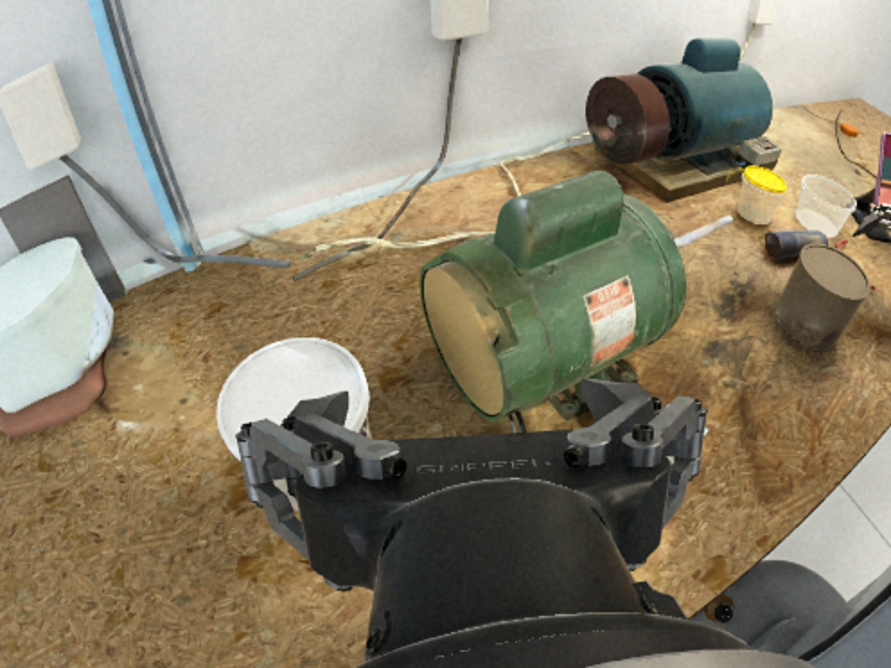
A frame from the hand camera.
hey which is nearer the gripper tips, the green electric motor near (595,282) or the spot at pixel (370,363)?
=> The green electric motor near (595,282)
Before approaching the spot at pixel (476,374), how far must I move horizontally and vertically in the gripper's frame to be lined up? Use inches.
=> Right 0.9 in, then down 2.5 in
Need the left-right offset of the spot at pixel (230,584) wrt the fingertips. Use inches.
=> Left 8.0 in
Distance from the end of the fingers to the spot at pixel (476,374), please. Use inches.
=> About 9.4 in
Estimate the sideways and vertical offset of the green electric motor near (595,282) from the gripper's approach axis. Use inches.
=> Right 4.8 in, then up 0.9 in
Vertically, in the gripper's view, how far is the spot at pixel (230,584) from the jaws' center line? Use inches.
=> Down 9.3 in
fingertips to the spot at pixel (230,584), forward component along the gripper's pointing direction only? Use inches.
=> About 5.1 in
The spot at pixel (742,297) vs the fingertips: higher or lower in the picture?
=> Higher
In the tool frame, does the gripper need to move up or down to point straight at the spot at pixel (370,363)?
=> Down
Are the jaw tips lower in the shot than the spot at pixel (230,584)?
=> No
